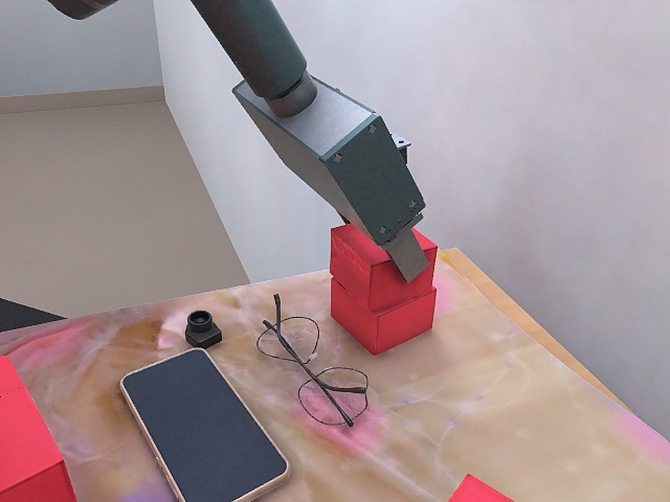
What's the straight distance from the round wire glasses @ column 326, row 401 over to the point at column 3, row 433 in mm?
216
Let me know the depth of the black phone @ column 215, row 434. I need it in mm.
411
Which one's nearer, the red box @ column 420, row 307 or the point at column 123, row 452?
point at column 123, row 452
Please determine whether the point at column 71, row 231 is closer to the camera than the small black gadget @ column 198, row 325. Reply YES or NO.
NO
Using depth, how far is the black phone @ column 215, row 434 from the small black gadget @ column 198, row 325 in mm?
113
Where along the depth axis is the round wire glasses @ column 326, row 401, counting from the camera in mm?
446
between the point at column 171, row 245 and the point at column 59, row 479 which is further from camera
point at column 171, row 245
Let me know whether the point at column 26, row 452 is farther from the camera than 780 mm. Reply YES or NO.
NO
